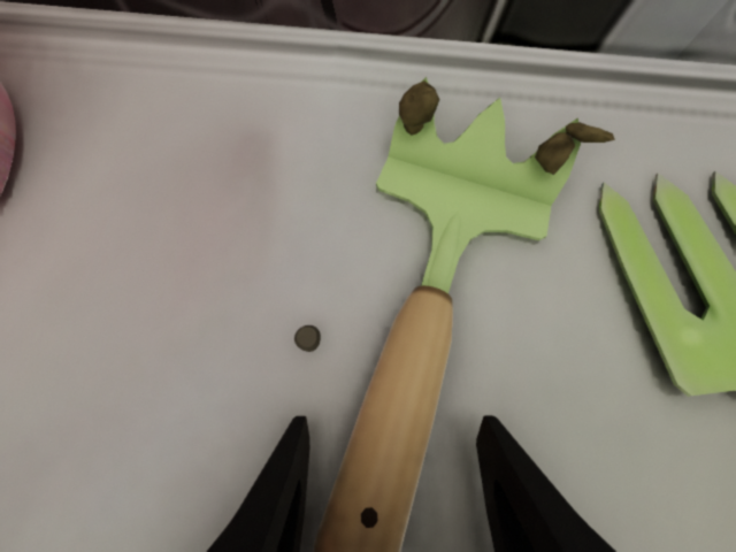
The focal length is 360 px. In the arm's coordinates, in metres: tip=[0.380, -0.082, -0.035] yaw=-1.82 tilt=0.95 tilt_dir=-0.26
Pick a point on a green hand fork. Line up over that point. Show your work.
Green hand fork: pixel (689, 349)
Where the gripper would land: (390, 424)
Error right in the image ≈ 0.101 m
Error up in the image ≈ 0.024 m
Image right, in the arm's axes = (cos(yaw), sin(yaw)) = (cos(-1.82), sin(-1.82)) = (-0.247, -0.969)
Image up, in the arm's axes = (-sin(yaw), cos(yaw)) = (0.969, -0.247)
Move = error right × image right + error up × image up = 0.101 × (-0.247, -0.969) + 0.024 × (0.969, -0.247) = (-0.002, -0.104) m
Goal = tip + move = (0.380, -0.082) + (-0.002, -0.104) = (0.378, -0.186) m
Length of the move = √((-0.002)² + (-0.104)²) = 0.104 m
Already lined up (within 0.02 m)? 0.104 ≥ 0.02, so no
